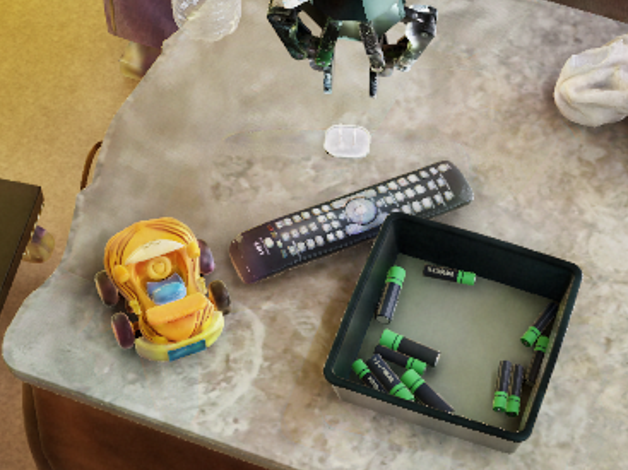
Query: Guess how far the small white plastic cover at (351,137) is from the lens. Answer in a sentence.
Result: The camera is 154 cm from the small white plastic cover at (351,137).
Query: Measure the straight-line distance from the small white plastic cover at (351,137) to the battery at (389,385). Tell me briefly.
Result: Just about 26 cm.
Query: Find the distance between the orange car at (177,320) and the camera. Tell me briefly.
Result: Roughly 138 cm from the viewpoint.
Query: From the camera, how far is the dark tray at (493,322)? Tell me briefly.
Result: Depth: 143 cm.
Query: Distance between the orange car at (177,320) and the black remote at (361,219) please
Tell me briefly.
Result: roughly 19 cm
Query: How far does the battery at (389,385) lie from the point of view of this shot? Tell me briefly.
Result: 138 cm.
Query: How far does the surface at (284,12) sit from the dark tray at (493,322)? Tell me briefly.
Result: Roughly 31 cm in a straight line.
Query: Taking 63 cm as the threshold, is the black remote at (361,219) beyond it from the camera? Return a boolean.
Result: true
